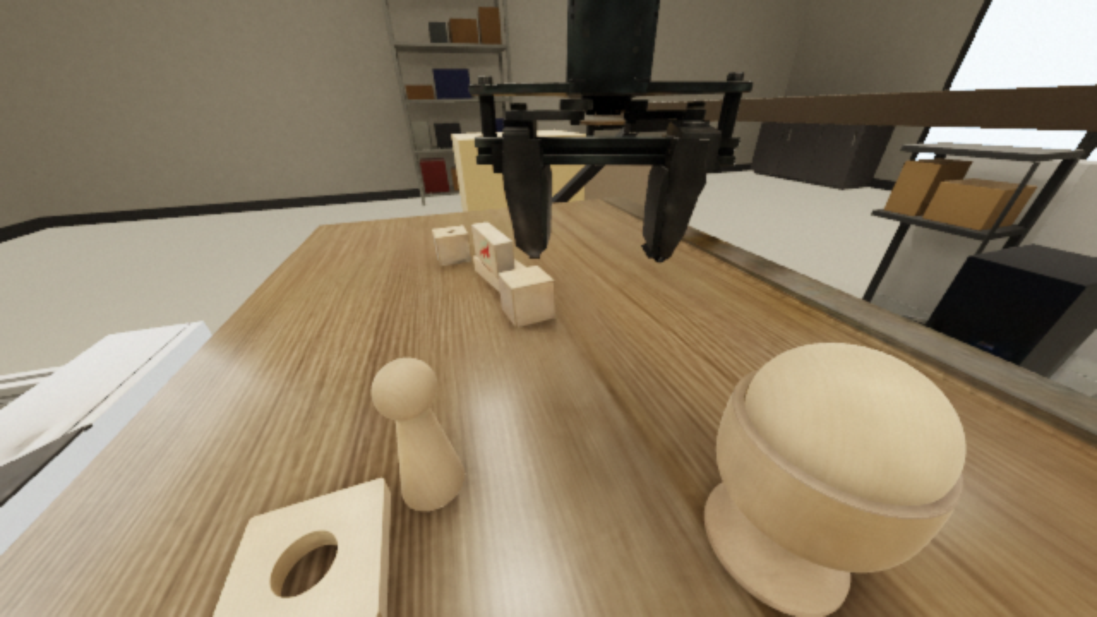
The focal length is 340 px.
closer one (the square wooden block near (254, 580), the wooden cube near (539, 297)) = square wooden block
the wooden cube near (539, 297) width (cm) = 4.0
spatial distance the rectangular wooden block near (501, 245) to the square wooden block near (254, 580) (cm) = 20.7
